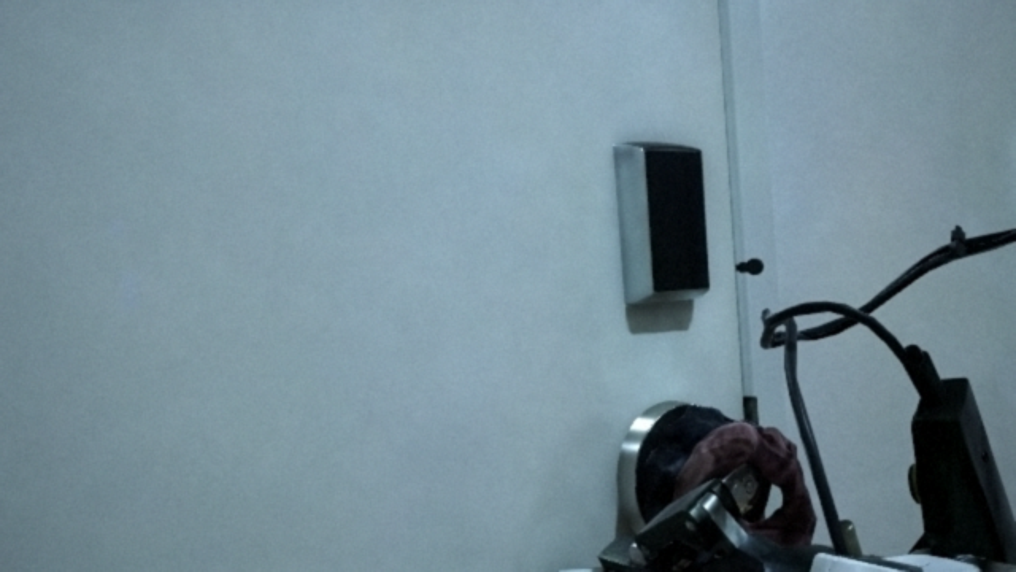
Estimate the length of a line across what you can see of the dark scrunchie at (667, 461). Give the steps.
Actual span ~ 6.7 cm
Edges: (646, 491), (716, 408)
Span in the image = sqrt((716 - 646)**2 + (491 - 408)**2) = 109 px
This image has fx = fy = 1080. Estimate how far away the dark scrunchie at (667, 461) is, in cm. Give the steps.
Depth = focal length * actual span / span in the image = 1080 * 6.7 / 109 = 66.4 cm
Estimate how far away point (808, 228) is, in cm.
78.0
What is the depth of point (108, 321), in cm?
48.2
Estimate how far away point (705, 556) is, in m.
0.54
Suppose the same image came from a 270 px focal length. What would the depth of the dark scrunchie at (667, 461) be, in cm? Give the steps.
Depth = focal length * actual span / span in the image = 270 * 6.7 / 109 = 16.6 cm
